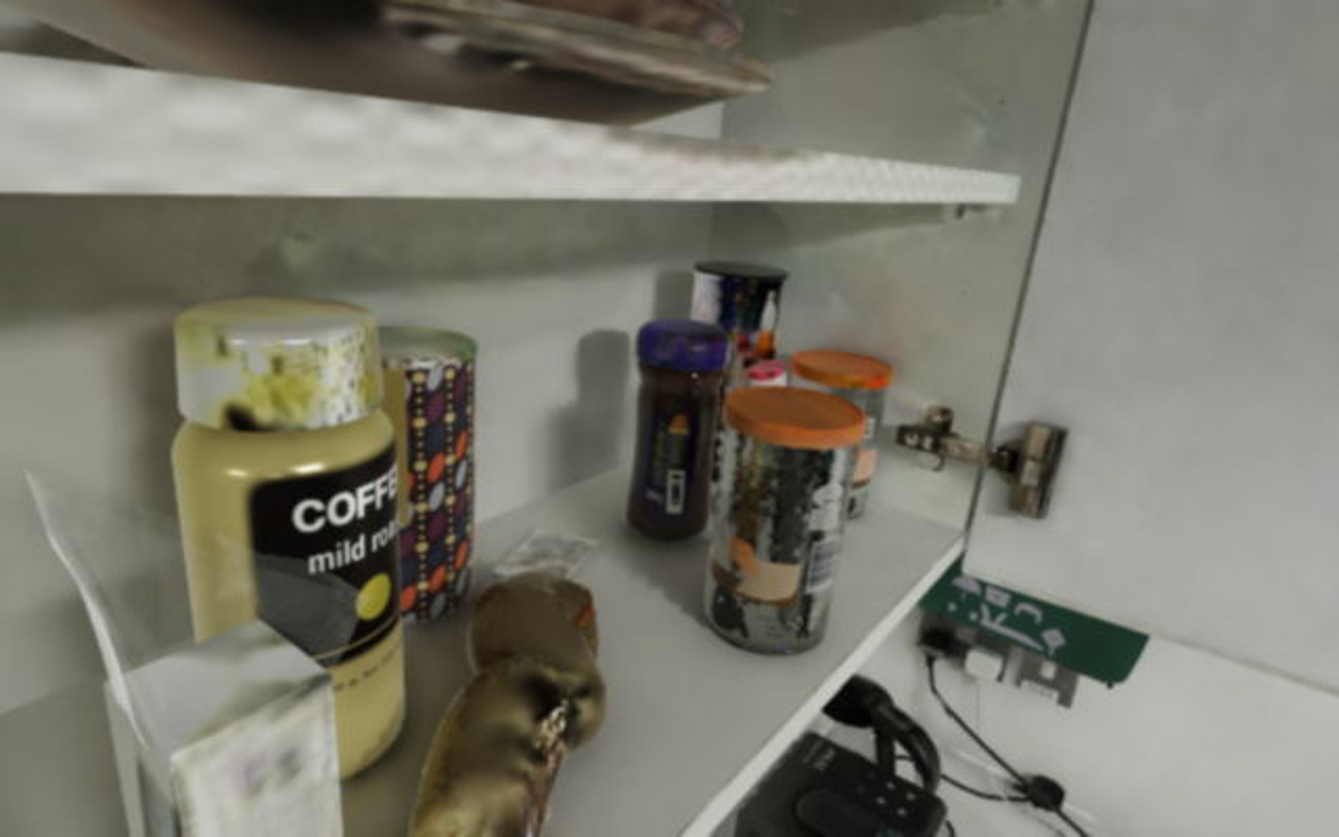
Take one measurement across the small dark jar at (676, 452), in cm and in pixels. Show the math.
True size ≈ 5.4 cm
Endpoints: (634, 448), (712, 456)
Apparent size = sqrt((712 - 634)^2 + (456 - 448)^2) = 78 px
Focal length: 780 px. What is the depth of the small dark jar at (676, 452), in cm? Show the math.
Distance from the camera = focal length * true size / apparent size = 780 * 5.4 / 78 = 54.0 cm
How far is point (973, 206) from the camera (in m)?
0.542
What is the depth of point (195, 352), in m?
0.257
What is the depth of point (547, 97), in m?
0.213
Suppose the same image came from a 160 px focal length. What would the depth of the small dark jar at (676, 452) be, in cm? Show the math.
Distance from the camera = focal length * true size / apparent size = 160 * 5.4 / 78 = 11.1 cm
